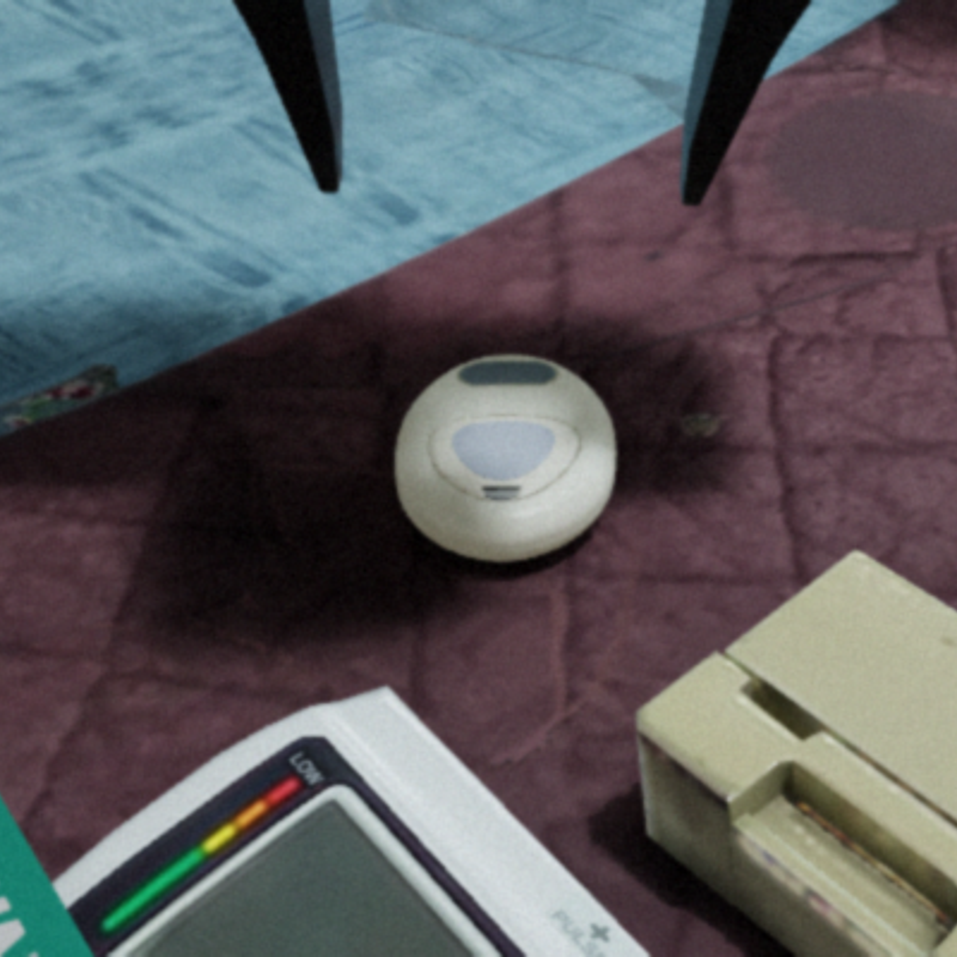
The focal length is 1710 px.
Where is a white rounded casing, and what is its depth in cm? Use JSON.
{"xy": [479, 450], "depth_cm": 41.1}
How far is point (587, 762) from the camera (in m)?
0.355
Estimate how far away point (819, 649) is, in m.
0.328
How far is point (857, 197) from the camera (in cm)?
53.6
